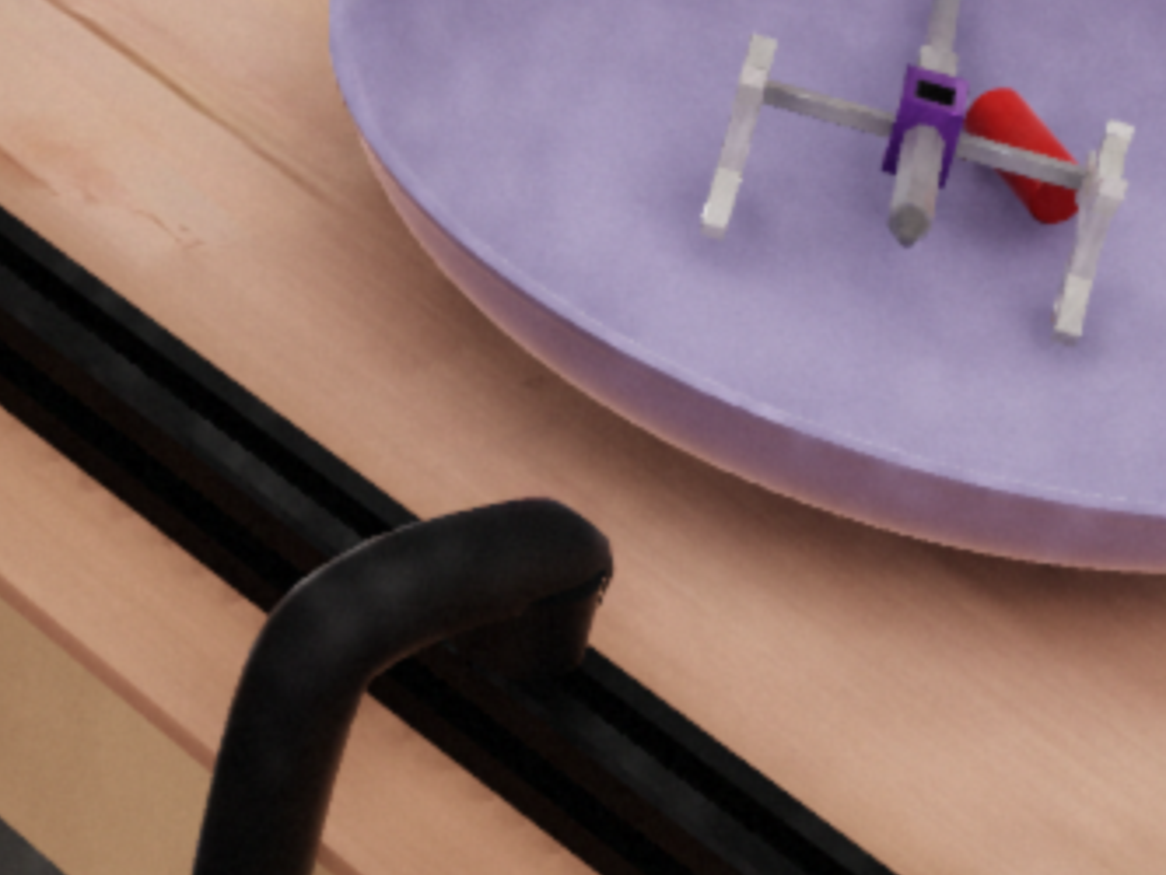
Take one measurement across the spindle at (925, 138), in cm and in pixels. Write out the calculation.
Real size ≈ 7.5 cm
Endpoints: (738, 82), (1123, 199)
Size in pixels = √((1123 − 738)² + (199 − 82)²) = 402 px
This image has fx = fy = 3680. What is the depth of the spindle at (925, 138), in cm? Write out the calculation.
Depth = focal length × real size ÷ size in pixels = 3680 × 7.5 ÷ 402 = 68.7 cm
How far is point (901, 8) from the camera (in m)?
0.801
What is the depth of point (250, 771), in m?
0.517
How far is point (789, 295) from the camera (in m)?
0.696
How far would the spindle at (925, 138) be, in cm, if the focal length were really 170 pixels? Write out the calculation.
Depth = focal length × real size ÷ size in pixels = 170 × 7.5 ÷ 402 = 3.2 cm
